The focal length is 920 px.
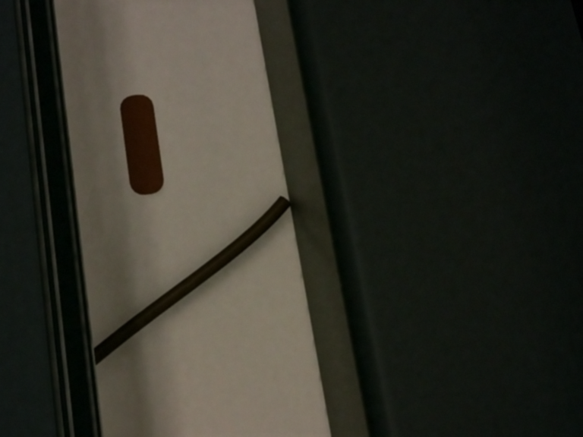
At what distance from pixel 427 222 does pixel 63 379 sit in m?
0.102

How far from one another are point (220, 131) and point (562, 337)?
136 millimetres

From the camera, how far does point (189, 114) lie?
1.004ft

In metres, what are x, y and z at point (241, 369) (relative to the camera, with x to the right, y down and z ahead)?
(-0.015, 0.047, 0.283)

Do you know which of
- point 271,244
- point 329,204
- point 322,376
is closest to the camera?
point 329,204

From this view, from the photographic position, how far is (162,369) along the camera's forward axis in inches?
11.07

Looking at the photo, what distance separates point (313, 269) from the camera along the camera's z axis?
263mm

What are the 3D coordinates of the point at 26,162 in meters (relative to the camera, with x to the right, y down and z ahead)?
(-0.044, -0.009, 0.153)

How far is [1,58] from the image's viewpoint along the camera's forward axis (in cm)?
15.8

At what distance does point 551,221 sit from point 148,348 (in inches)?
5.04

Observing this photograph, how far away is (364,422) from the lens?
216 millimetres

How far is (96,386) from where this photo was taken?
0.208 metres

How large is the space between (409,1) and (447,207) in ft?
0.187

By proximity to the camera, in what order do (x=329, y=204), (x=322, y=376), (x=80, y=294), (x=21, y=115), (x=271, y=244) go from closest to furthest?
1. (x=21, y=115)
2. (x=80, y=294)
3. (x=329, y=204)
4. (x=322, y=376)
5. (x=271, y=244)

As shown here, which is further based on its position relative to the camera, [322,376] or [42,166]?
[322,376]

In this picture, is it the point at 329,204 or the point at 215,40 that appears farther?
the point at 215,40

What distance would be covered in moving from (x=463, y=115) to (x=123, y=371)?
12.9 centimetres

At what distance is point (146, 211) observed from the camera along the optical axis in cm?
29.5

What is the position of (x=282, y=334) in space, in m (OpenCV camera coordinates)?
(-0.003, 0.037, 0.288)

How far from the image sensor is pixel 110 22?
1.028 ft

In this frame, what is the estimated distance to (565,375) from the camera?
0.216 metres

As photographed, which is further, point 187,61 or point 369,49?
point 187,61

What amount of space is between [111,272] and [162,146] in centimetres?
4.5
